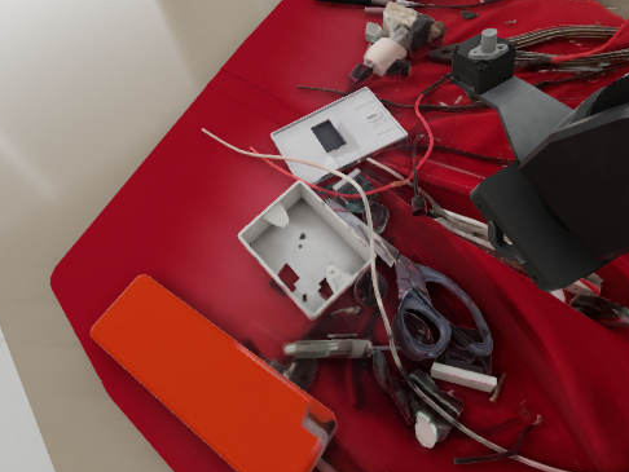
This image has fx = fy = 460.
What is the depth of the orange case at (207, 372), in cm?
40.1
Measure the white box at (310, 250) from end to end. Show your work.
Real span ≈ 9.8 cm
Edges: (269, 205), (345, 289)
Span in pixels = √((345 − 269)² + (289 − 205)²) = 113 px
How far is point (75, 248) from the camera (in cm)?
51.9
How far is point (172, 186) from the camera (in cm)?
54.4
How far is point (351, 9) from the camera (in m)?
0.675
